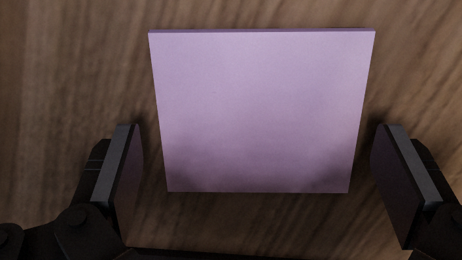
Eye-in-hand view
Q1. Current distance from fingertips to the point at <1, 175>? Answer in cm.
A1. 11.4 centimetres

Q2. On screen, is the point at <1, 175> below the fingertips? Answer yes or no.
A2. Yes

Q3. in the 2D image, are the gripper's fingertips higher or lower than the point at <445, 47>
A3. Lower

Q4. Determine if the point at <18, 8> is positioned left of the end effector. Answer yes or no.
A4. Yes

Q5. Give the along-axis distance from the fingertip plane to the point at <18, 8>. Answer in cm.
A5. 0.7 centimetres

